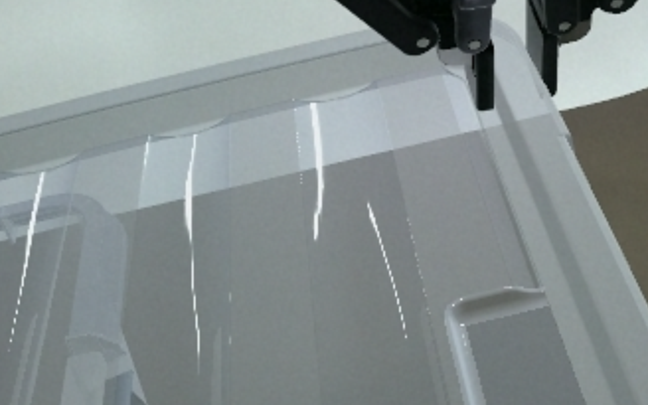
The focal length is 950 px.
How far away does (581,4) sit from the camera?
31.6 cm

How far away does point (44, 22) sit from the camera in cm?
101.8

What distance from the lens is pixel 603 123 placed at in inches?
27.72

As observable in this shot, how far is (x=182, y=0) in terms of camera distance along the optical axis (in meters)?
0.994

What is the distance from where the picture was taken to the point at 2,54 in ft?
3.225

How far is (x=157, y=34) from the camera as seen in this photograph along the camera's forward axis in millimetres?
951

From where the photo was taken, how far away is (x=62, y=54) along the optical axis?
3.146 ft

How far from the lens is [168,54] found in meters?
0.918
